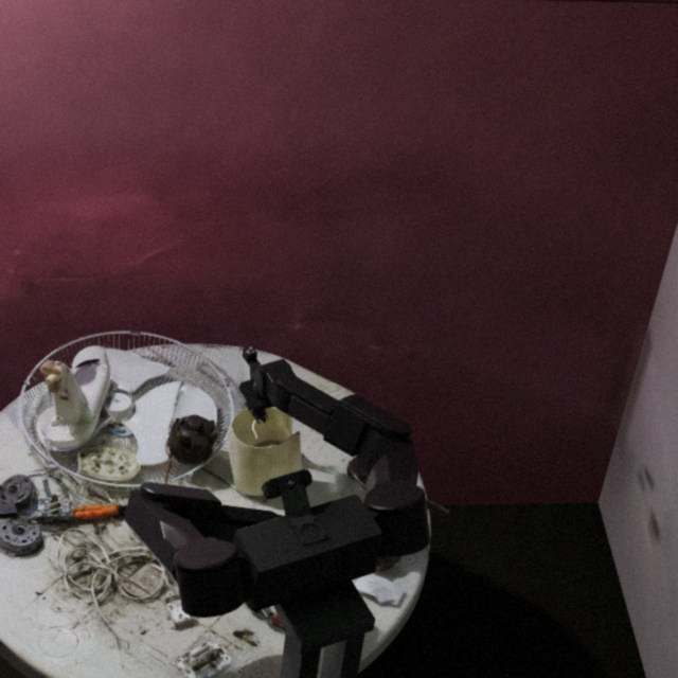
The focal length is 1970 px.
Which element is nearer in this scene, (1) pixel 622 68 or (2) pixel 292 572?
(2) pixel 292 572

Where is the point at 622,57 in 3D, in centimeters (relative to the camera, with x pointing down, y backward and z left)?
(-65.3, -457.4, -65.8)

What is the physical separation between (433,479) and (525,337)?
58.1cm

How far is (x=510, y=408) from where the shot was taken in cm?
537.1

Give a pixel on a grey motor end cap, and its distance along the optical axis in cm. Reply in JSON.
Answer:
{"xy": [11, 498], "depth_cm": 441.2}

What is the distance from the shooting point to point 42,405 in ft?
15.239

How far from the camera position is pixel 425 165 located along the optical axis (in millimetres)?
4736

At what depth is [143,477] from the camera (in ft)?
14.866

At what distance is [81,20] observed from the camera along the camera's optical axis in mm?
4335

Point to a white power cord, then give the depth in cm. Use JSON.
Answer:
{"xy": [66, 573], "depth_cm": 429.5}

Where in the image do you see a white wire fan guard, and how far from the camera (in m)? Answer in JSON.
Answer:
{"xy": [50, 469], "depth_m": 4.447}

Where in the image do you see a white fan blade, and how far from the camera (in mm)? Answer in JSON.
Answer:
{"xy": [154, 420], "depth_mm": 4628}

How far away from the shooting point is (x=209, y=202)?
186.65 inches

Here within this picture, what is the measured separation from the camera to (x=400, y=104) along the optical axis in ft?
15.081

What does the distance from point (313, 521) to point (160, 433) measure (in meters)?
0.947

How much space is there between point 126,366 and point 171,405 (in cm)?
16.2

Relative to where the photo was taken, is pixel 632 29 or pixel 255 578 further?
pixel 632 29

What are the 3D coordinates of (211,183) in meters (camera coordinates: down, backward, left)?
(-0.370, -4.700, 0.305)

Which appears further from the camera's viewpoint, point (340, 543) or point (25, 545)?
point (25, 545)

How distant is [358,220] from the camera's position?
190.34 inches

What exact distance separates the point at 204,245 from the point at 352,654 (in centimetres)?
137.1
